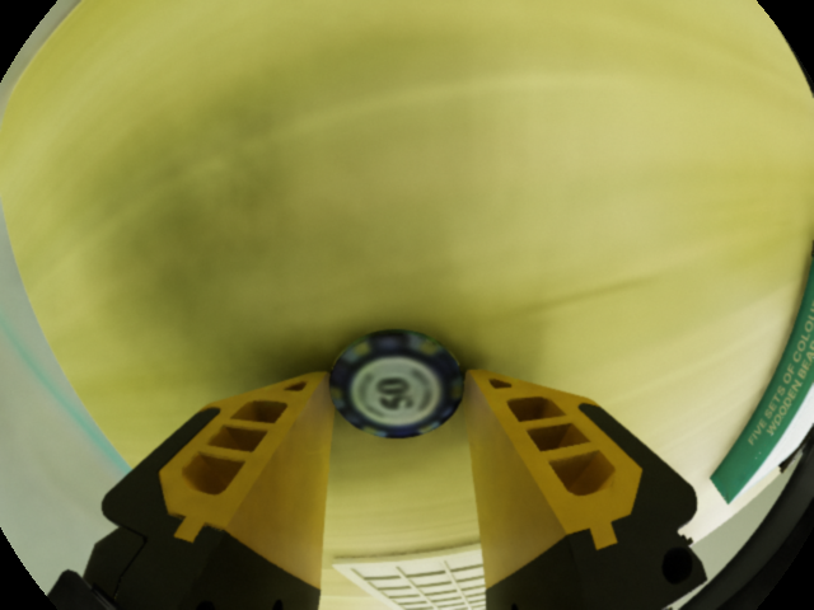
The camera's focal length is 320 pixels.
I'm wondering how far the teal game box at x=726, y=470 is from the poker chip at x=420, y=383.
about 272 mm
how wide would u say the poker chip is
about 39 mm
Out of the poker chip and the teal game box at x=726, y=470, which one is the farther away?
the teal game box
